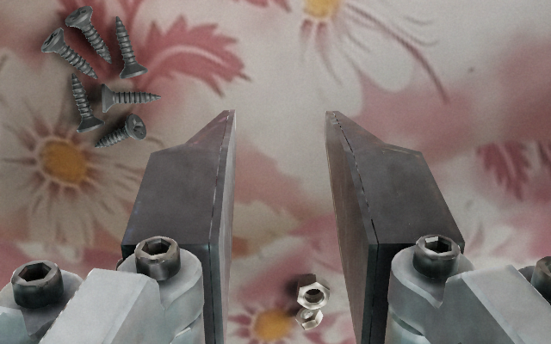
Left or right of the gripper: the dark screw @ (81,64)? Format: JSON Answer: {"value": "left"}
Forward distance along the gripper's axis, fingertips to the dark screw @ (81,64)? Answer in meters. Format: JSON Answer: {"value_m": 0.041}
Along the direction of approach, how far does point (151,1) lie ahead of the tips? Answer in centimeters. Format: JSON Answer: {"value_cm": 4.5}
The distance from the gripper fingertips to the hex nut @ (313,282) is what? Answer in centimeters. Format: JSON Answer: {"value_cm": 8.6}
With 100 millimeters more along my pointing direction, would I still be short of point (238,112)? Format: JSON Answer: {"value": false}
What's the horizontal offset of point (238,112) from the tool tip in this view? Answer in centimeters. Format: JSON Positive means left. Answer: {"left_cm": 1.1}
